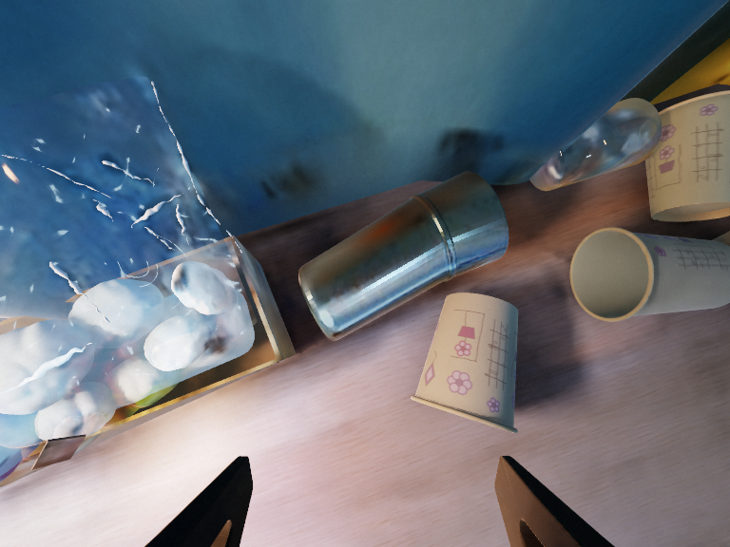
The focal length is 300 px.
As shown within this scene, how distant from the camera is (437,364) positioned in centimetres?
21.0

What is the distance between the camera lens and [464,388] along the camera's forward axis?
19.2 centimetres

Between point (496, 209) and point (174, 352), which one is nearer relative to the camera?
point (174, 352)

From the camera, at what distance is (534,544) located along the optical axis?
7.8cm

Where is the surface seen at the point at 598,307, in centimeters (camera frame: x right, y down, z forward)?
(19.6, 2.8, 25.3)

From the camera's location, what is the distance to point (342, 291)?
204 millimetres

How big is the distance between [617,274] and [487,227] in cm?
15.5

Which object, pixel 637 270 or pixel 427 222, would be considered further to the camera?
pixel 637 270

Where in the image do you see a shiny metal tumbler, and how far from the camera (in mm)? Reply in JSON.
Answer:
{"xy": [439, 227], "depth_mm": 206}

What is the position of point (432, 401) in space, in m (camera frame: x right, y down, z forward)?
(0.045, 0.084, 0.198)

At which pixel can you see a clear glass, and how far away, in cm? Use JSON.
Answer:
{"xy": [633, 119], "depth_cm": 23.8}

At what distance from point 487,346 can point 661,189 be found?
0.697ft

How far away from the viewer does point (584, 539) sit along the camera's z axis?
6.1 cm

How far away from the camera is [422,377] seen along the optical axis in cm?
22.0

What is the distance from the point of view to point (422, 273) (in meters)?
0.213

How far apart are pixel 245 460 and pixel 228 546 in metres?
0.019

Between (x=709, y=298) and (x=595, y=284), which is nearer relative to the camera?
(x=709, y=298)

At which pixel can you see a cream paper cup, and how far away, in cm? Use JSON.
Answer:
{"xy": [642, 267], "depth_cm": 26.7}

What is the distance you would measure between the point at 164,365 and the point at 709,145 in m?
0.415

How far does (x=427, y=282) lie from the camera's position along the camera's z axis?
222 mm
